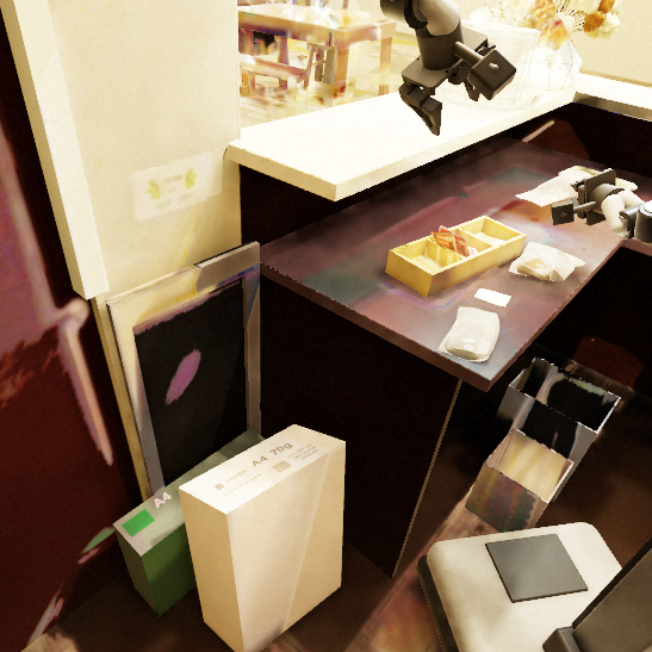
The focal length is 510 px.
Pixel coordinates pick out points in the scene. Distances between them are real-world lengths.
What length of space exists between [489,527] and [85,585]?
113.1 cm

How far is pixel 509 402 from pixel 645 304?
2.625 ft

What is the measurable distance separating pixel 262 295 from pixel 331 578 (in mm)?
749

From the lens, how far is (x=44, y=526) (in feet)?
3.346

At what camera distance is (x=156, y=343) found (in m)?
0.992

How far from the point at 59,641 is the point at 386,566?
2.726ft

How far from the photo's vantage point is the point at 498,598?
1125 millimetres

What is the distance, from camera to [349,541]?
1415mm

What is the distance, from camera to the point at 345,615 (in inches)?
49.40

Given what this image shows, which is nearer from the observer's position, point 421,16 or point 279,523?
point 421,16

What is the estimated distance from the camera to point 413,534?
1.461 m

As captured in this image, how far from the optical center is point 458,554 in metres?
1.206

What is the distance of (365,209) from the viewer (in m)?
1.386

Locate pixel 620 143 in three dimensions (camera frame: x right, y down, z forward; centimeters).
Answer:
(100.2, -60.5, 180.5)

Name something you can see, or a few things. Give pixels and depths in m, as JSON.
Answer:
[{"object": "framed black board", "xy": [209, 321], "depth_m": 1.078}]

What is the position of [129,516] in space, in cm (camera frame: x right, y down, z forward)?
(-44.5, 43.8, 111.2)
